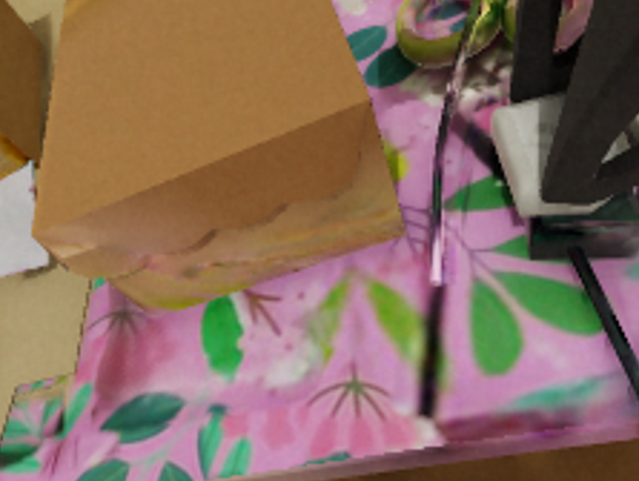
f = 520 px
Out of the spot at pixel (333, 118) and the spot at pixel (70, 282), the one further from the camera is the spot at pixel (70, 282).
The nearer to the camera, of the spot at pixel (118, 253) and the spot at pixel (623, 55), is the spot at pixel (623, 55).
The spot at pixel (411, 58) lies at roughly 9.7 in from the camera.
